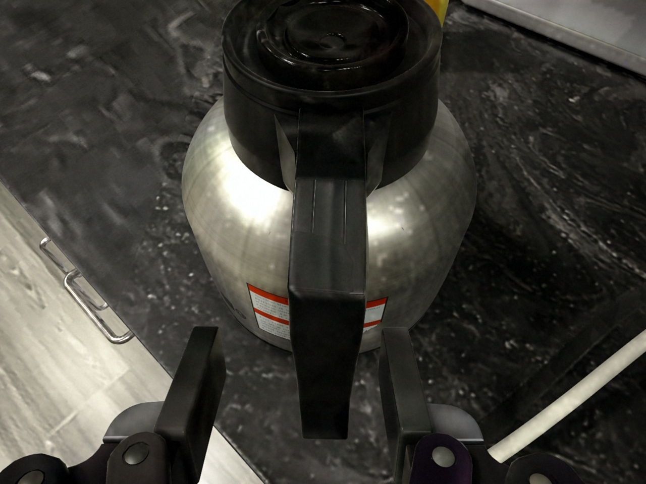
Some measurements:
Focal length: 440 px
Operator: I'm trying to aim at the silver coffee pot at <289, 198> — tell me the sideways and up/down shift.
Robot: 0.8 cm left, then 1.8 cm up
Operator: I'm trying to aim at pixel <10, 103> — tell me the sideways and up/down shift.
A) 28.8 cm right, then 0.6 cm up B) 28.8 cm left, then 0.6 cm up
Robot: B
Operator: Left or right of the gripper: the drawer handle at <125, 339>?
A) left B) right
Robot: A
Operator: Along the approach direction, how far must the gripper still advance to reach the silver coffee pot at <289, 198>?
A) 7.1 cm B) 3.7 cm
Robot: A
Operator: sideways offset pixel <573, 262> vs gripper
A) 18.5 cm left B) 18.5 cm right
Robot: B
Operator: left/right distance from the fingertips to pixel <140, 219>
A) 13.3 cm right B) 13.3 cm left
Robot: B
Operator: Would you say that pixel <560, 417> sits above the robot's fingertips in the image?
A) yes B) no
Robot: B
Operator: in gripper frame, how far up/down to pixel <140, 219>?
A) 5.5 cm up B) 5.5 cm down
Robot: B
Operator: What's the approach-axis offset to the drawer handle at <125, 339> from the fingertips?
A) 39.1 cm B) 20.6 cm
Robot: B
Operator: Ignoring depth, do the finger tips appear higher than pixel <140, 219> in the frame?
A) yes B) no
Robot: B
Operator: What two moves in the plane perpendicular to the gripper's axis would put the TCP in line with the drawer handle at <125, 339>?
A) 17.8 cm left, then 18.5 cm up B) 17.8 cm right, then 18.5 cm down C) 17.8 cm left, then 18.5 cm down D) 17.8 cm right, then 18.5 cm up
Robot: C
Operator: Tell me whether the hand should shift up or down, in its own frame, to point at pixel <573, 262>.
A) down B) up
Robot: A
